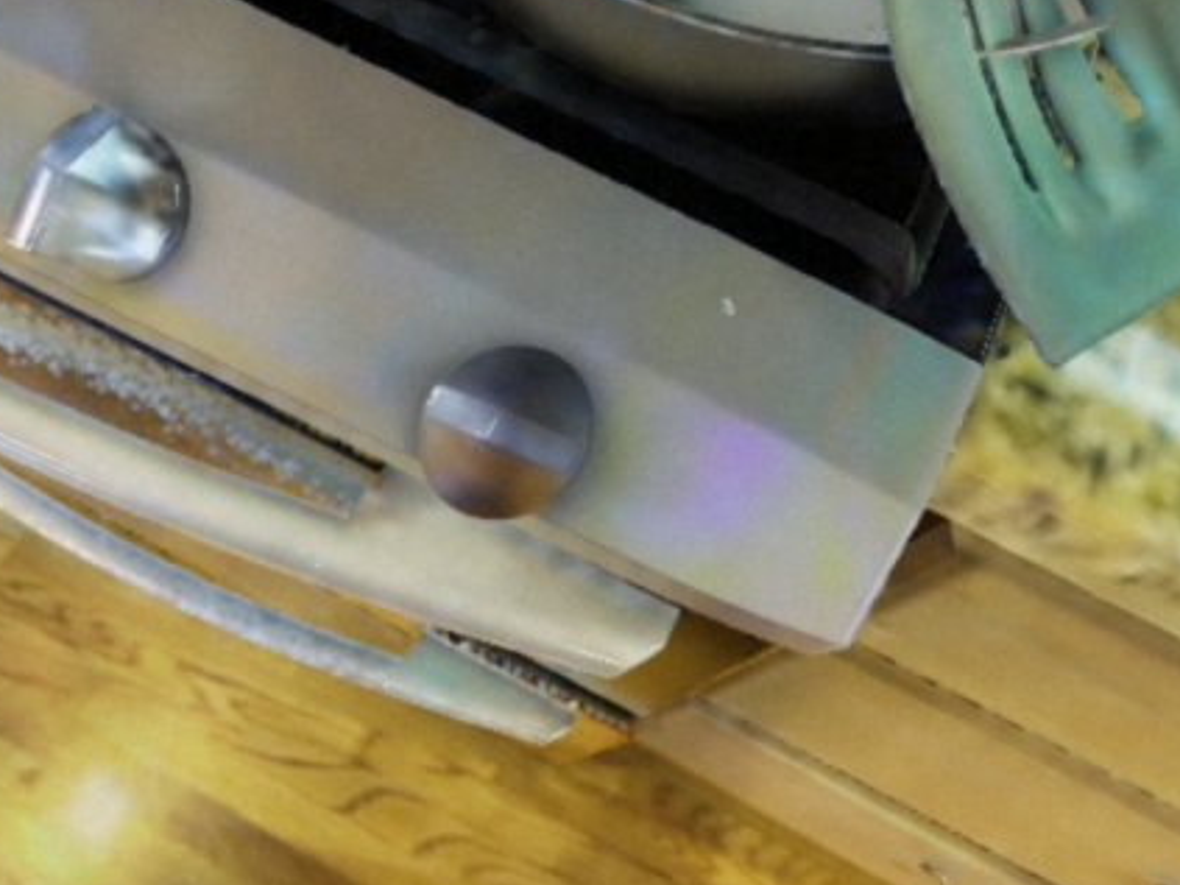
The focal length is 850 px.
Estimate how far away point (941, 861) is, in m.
0.72
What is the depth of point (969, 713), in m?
0.44
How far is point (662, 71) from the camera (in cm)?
21.4
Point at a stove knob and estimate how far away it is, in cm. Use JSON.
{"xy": [96, 174], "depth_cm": 22.9}
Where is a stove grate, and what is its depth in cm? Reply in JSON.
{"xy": [760, 182], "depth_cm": 24.4}
